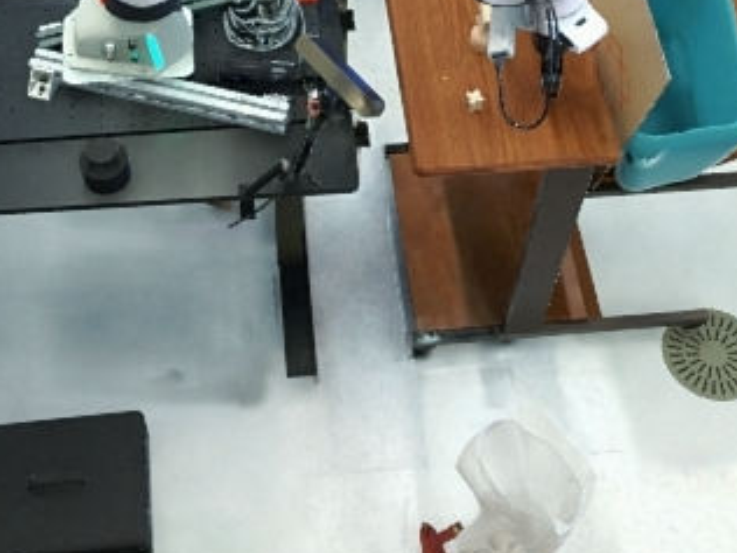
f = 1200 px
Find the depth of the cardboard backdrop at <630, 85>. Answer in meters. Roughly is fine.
2.0 meters
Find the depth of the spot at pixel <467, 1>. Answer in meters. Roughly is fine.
2.2 meters
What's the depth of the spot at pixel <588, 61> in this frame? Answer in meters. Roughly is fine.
2.1 meters
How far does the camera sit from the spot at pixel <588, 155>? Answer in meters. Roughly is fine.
2.0 meters
